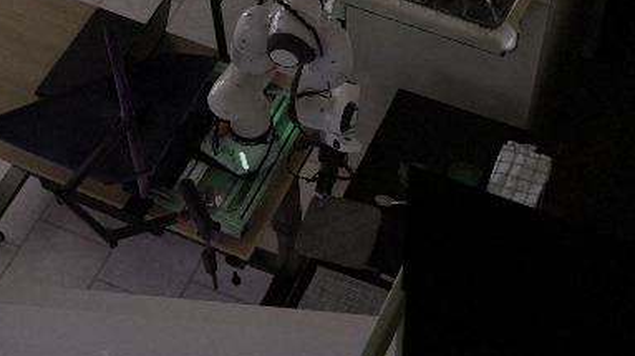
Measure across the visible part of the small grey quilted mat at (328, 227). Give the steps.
Actual size ≈ 20.8 cm
Opposite edges: (302, 221), (375, 240)
Apparent size = √((375 - 302)² + (240 - 221)²) = 75 px
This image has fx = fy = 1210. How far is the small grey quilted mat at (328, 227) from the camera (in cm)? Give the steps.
Depth = focal length · actual size / apparent size = 1210 · 20.8 / 75 = 335.6 cm
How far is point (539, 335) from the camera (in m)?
1.61
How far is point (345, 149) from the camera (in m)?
3.23
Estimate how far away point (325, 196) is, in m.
3.39
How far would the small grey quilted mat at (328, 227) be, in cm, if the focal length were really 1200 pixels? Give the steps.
Depth = focal length · actual size / apparent size = 1200 · 20.8 / 75 = 332.8 cm
